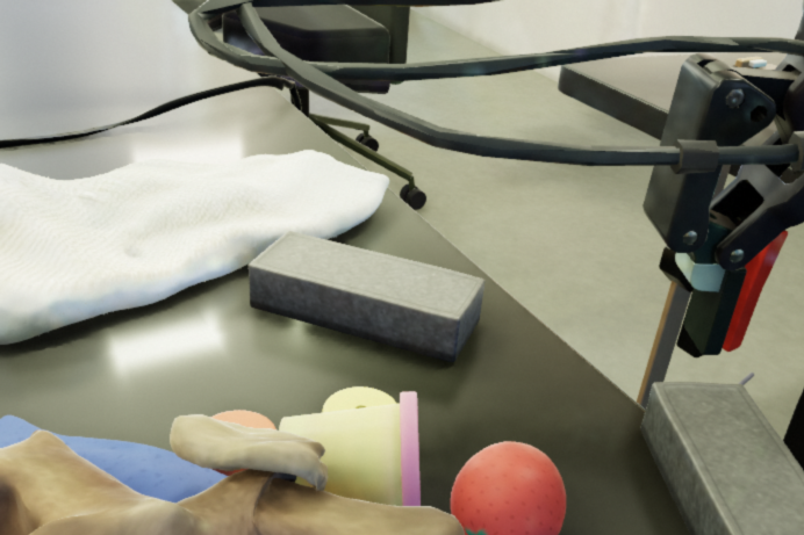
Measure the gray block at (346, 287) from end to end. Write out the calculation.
Real size ~ 13.1 cm
Opposite edges: (252, 261), (477, 323)
Apparent size = sqrt((477 - 252)**2 + (323 - 261)**2) = 233 px
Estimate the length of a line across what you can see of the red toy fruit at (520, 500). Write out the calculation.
Real size ~ 4.6 cm
Opposite edges: (450, 500), (565, 500)
Apparent size = 565 - 450 = 115 px
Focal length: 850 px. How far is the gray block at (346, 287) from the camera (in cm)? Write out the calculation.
Depth = focal length * real size / apparent size = 850 * 13.1 / 233 = 47.8 cm
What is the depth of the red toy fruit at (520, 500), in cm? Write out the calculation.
Depth = focal length * real size / apparent size = 850 * 4.6 / 115 = 34.0 cm
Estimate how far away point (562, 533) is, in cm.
36.5
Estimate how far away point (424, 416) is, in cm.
42.4
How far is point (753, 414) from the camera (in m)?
0.401
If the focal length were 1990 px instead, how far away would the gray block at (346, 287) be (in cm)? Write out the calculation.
Depth = focal length * real size / apparent size = 1990 * 13.1 / 233 = 111.9 cm
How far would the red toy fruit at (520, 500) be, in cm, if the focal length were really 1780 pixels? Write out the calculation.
Depth = focal length * real size / apparent size = 1780 * 4.6 / 115 = 71.2 cm
